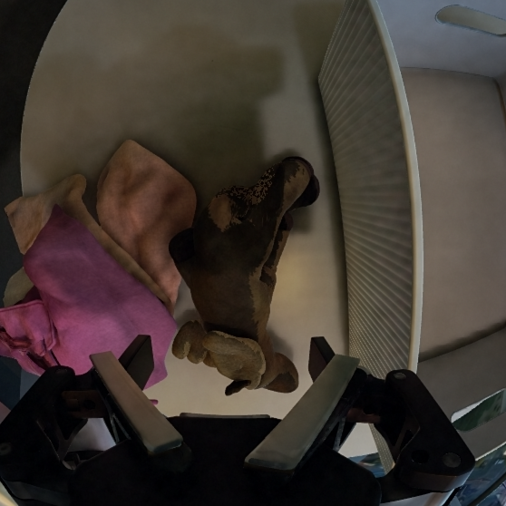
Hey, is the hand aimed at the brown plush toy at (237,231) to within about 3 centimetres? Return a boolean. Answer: false
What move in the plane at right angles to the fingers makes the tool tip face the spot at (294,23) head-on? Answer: right: 6.2 centimetres and up: 27.5 centimetres
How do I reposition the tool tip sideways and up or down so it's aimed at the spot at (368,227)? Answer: right: 9.6 centimetres and up: 6.5 centimetres
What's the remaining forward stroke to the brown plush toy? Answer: 5.7 centimetres
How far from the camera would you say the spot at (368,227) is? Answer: 18.9 centimetres
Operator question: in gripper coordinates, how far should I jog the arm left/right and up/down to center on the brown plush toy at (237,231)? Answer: right: 0.3 centimetres and up: 5.9 centimetres
